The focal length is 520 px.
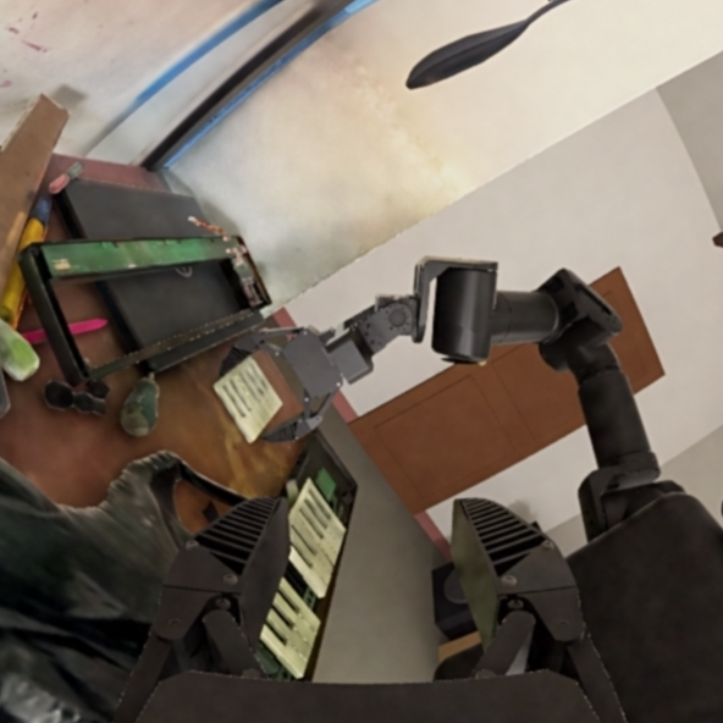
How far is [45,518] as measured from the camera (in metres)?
0.220

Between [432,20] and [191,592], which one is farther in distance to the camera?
[432,20]

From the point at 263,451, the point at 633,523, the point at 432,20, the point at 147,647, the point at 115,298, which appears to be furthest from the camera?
the point at 432,20

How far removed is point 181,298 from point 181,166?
0.347m

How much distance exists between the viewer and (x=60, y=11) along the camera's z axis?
444mm

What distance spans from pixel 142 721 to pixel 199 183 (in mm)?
873

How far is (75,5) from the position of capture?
45.1 cm

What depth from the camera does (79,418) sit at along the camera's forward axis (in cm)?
39.2

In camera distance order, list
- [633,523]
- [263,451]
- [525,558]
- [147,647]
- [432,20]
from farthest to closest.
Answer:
[432,20] > [263,451] > [633,523] > [525,558] > [147,647]

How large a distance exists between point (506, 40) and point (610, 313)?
2.184ft

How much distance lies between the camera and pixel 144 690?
90 mm

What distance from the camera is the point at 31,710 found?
153mm

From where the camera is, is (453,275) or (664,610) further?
(453,275)

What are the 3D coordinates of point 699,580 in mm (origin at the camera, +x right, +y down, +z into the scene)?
(313, 214, 390)

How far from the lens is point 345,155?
0.790 metres

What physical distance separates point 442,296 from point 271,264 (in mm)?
356

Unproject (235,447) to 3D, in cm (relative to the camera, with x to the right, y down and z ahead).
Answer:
(-14.8, 10.3, 59.8)

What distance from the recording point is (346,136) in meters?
0.780

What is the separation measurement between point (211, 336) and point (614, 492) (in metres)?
0.566

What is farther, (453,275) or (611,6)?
(611,6)

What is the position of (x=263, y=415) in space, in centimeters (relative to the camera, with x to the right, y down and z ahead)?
(-13.1, 7.4, 68.8)

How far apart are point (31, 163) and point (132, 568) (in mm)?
433

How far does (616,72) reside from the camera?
0.698 meters
